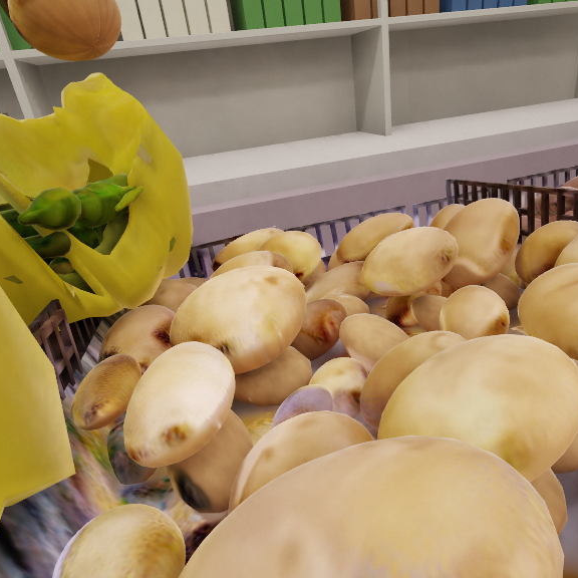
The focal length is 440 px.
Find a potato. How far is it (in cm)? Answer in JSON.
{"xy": [212, 315], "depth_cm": 29.3}
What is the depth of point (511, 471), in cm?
12.2
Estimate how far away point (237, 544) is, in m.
0.123
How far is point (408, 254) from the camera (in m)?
0.342
